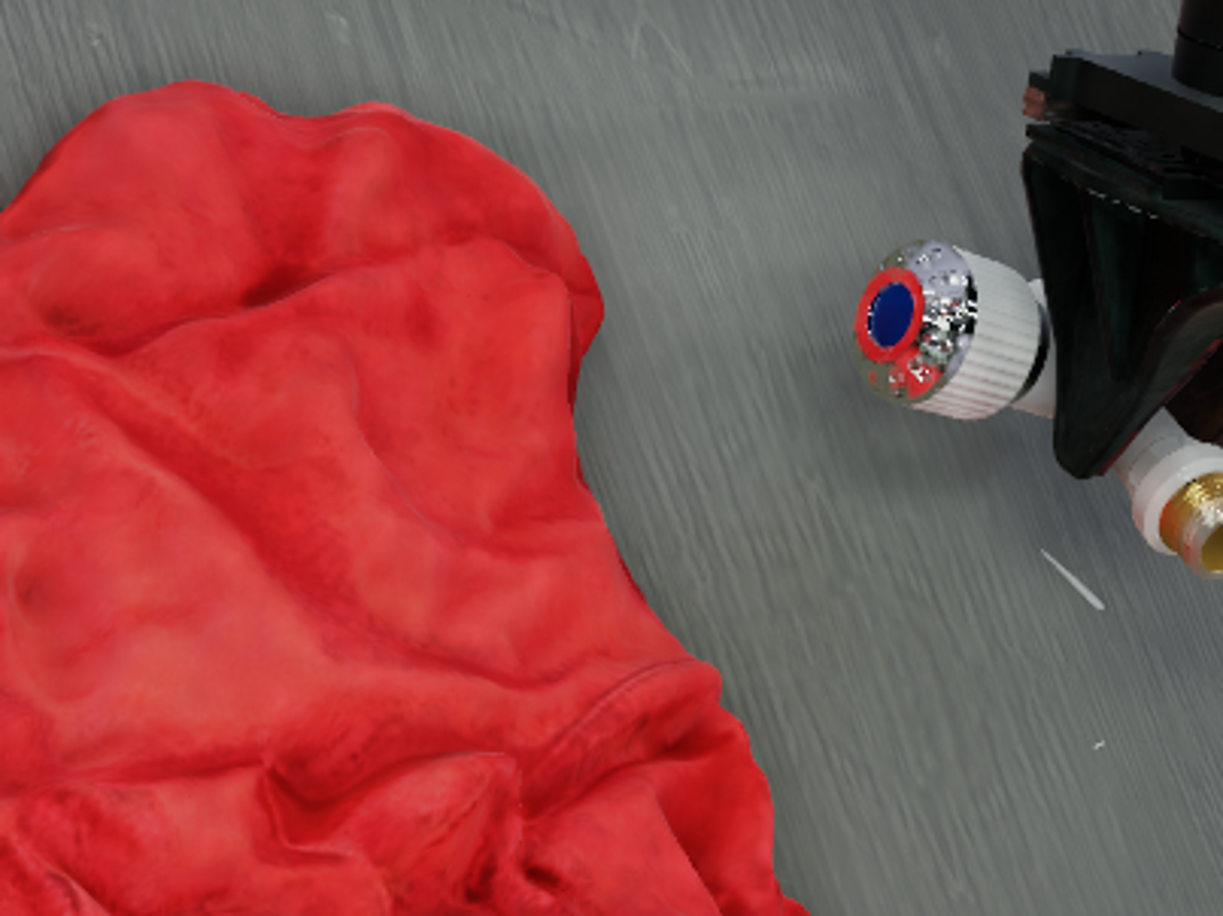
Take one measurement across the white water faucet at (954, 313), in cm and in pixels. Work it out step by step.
Physical size ≈ 4.0 cm
Opposite edges: (954, 246), (954, 417)
Size in pixels = 417 − 246 = 171 px
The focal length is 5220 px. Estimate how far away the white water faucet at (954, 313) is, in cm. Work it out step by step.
Distance from the camera = focal length × physical size ÷ size in pixels = 5220 × 4.0 ÷ 171 = 122.1 cm
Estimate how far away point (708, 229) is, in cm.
125.9
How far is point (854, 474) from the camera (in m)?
1.25
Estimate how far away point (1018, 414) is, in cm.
128.1
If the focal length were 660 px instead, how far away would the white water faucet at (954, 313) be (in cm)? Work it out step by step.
Distance from the camera = focal length × physical size ÷ size in pixels = 660 × 4.0 ÷ 171 = 15.4 cm
